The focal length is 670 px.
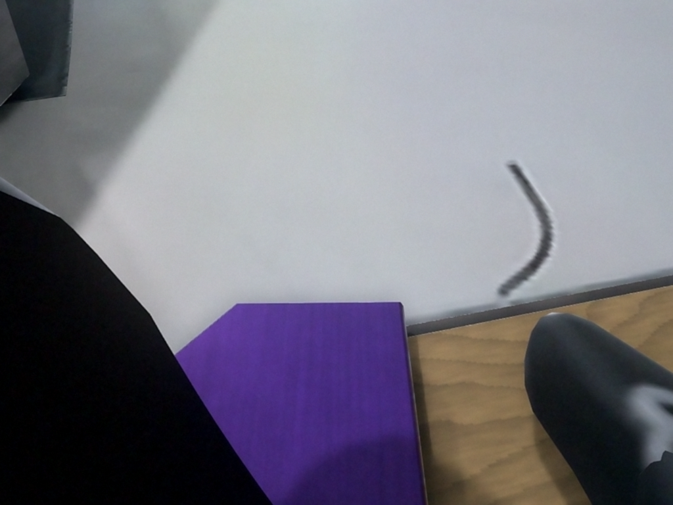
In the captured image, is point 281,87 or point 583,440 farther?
point 281,87

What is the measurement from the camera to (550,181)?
0.514 feet

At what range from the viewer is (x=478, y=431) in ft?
0.350

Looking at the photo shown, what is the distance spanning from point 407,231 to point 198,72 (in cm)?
9.0

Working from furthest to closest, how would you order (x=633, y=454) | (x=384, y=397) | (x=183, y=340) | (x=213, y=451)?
(x=183, y=340) → (x=384, y=397) → (x=633, y=454) → (x=213, y=451)

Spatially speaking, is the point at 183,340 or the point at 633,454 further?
the point at 183,340

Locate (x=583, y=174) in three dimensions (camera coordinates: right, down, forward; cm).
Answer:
(5.9, -1.9, 15.9)

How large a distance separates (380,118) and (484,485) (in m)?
0.105

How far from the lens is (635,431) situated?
61 mm

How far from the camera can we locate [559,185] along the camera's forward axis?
0.156 metres

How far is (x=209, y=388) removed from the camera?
9.8 cm

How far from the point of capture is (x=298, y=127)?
0.174 m

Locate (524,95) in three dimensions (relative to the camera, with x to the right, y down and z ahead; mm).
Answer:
(53, -44, 186)

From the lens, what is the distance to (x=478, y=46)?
209 mm

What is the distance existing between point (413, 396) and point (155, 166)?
0.093 m

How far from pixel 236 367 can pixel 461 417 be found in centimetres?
3.7

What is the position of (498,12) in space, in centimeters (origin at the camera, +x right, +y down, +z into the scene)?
(5.5, -8.2, 22.8)

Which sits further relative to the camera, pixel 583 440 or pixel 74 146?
pixel 74 146

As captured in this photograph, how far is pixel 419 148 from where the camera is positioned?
0.167 meters

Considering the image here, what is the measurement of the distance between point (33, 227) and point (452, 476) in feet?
0.300

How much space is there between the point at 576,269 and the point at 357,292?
0.045 meters

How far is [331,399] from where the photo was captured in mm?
97

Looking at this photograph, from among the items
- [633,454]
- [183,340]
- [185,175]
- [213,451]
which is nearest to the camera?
[213,451]
